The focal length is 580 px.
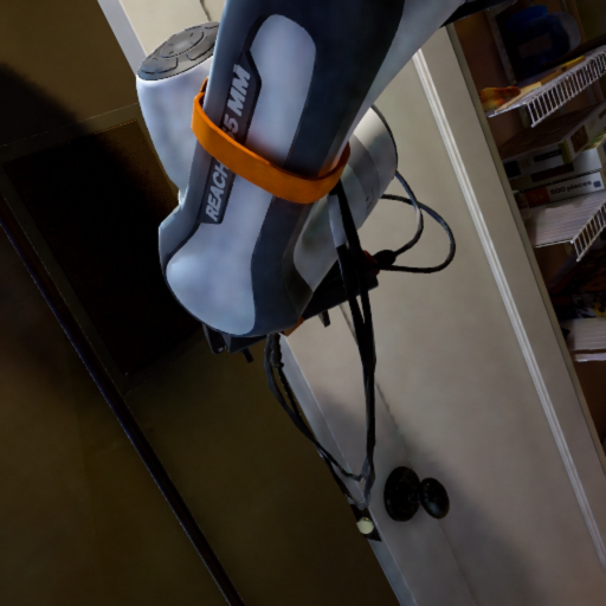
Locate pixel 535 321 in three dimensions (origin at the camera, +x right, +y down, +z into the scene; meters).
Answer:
(0.431, 0.034, 1.068)

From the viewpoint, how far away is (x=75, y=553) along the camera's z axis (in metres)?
0.742

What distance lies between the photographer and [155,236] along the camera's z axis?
0.868 meters

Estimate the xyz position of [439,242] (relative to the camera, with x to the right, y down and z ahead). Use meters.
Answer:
(0.215, -0.096, 0.907)

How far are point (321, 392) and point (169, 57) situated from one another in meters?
0.427

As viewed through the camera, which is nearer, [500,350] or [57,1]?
[57,1]

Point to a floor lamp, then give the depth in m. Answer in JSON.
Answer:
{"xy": [47, 290], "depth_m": 0.580}

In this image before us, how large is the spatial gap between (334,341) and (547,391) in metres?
0.563

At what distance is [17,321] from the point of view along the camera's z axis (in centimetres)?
72.6

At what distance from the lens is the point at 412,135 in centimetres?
88.9

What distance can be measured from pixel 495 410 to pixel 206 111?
33.44 inches

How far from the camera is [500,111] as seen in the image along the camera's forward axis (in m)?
1.131

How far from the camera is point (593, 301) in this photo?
141.6 cm

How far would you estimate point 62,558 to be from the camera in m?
0.731

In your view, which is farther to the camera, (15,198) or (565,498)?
(565,498)

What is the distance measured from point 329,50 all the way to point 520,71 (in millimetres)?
1868

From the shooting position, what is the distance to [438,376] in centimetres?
86.6
